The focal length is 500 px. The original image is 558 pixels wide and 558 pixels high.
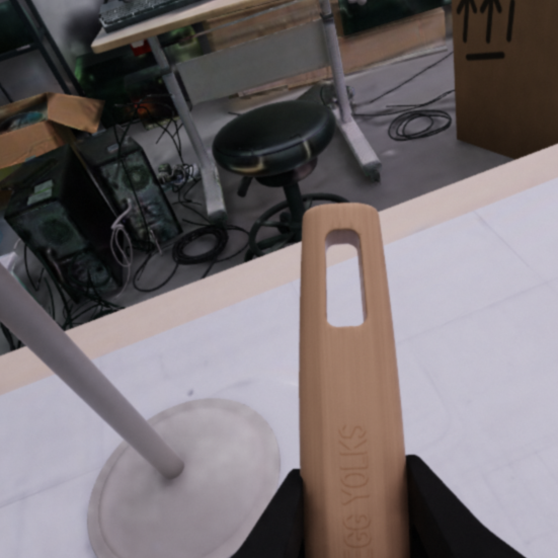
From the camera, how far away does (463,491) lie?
29.3cm

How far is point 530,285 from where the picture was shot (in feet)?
1.34

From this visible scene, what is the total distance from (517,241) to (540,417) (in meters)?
0.20

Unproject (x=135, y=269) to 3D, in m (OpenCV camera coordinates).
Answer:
(-0.480, -0.018, 1.802)

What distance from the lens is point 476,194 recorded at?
56.2 cm

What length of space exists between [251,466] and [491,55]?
1.60 m

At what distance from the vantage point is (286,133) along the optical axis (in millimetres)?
1232

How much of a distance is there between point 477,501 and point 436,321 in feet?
0.53

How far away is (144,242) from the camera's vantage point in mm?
1847

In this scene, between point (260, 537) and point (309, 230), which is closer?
point (260, 537)

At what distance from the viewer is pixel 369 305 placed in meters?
0.10

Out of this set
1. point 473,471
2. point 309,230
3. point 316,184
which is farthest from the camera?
point 316,184

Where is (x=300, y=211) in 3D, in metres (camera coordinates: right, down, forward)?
(0.067, -0.181, 1.435)

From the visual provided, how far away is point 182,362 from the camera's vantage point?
0.46m

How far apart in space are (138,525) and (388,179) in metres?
1.62

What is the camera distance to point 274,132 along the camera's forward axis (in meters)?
1.25

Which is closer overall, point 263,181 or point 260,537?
point 260,537
